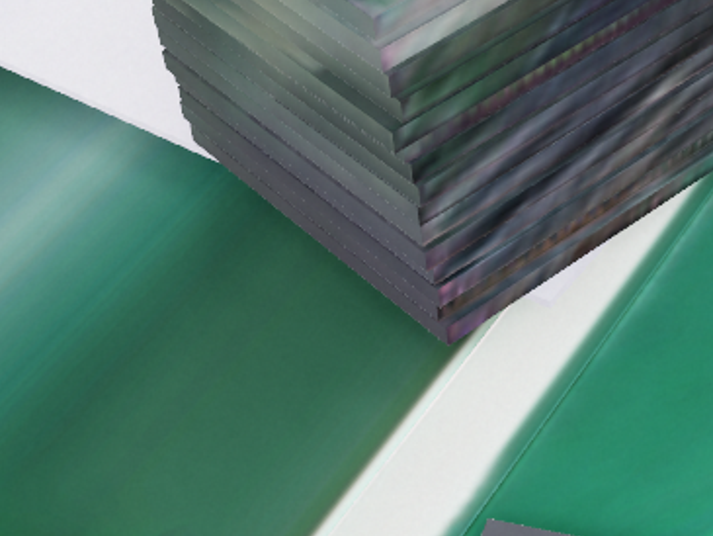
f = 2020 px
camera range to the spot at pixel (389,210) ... 80.7 centimeters
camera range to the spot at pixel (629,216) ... 87.3 centimeters
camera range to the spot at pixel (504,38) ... 76.0 centimeters
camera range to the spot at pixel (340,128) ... 80.0 centimeters
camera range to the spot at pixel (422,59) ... 74.1 centimeters
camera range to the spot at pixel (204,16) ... 85.1 centimeters
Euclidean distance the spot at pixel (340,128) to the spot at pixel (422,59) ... 7.0 centimeters
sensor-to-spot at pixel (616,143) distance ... 84.1 centimeters
